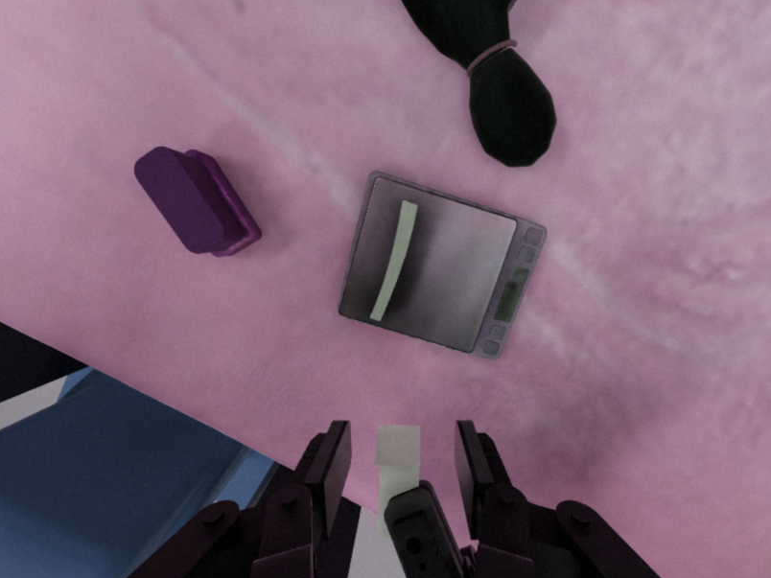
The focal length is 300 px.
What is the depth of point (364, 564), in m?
1.240
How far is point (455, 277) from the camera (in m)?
0.209
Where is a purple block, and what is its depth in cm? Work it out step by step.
Position in the image: (208, 203)
Opposite edges: (166, 220), (228, 179)
Size in pixels = √((228 - 166)² + (220 - 179)²) = 74 px
True size ≈ 4.8 cm
Distance = focal length × true size / size in pixels = 300 × 4.8 / 74 = 19.5 cm
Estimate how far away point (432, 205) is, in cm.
19.8
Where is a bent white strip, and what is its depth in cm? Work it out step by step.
Position in the image: (406, 438)
Opposite edges: (379, 481), (419, 481)
Size in pixels = 419 - 379 = 40 px
True size ≈ 1.8 cm
Distance = focal length × true size / size in pixels = 300 × 1.8 / 40 = 13.5 cm
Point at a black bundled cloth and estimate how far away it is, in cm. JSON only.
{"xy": [509, 133], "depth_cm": 17.3}
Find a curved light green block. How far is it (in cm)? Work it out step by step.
Position in the image: (401, 234)
Opposite edges: (378, 320), (411, 202)
Size in pixels = √((411 - 378)² + (320 - 202)²) = 123 px
True size ≈ 7.6 cm
Distance = focal length × true size / size in pixels = 300 × 7.6 / 123 = 18.5 cm
